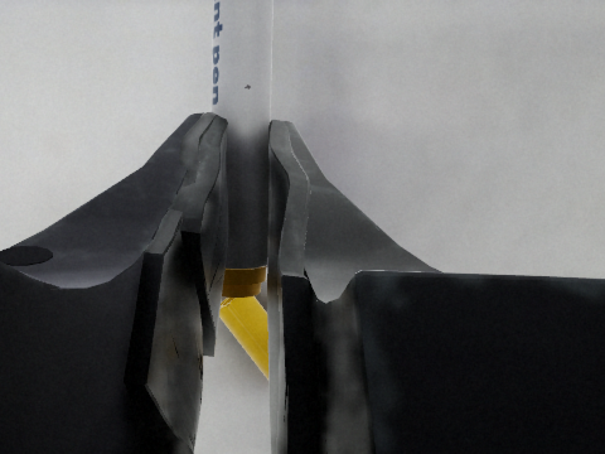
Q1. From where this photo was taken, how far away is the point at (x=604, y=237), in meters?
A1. Approximately 0.220 m.

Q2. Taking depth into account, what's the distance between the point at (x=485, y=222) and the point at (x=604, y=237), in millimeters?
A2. The distance is about 37 mm.

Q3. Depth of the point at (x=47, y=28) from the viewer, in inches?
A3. Depth: 8.1 in.

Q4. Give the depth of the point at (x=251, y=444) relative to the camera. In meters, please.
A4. I'd say 0.225 m.

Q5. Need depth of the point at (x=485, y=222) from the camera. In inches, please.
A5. Close to 8.6 in.

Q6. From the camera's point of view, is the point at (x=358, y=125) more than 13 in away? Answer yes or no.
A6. No.

